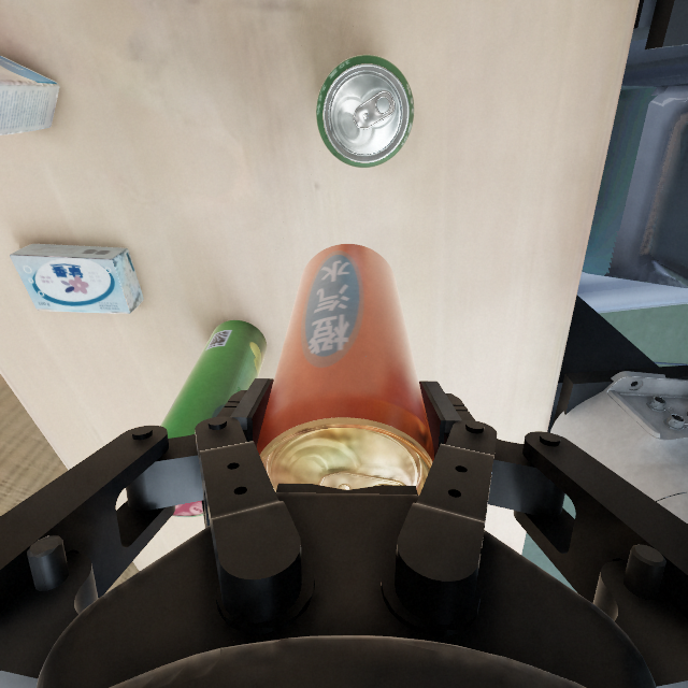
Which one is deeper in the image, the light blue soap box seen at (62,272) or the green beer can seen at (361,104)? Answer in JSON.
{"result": "light blue soap box"}
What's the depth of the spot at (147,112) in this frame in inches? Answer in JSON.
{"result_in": 13.9}
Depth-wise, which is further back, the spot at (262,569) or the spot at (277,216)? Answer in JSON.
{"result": "spot at (277,216)"}
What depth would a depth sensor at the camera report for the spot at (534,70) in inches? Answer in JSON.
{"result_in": 13.2}
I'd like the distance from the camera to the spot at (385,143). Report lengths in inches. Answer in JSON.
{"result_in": 10.5}
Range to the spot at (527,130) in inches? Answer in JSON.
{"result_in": 14.1}
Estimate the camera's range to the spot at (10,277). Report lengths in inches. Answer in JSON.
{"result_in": 17.3}
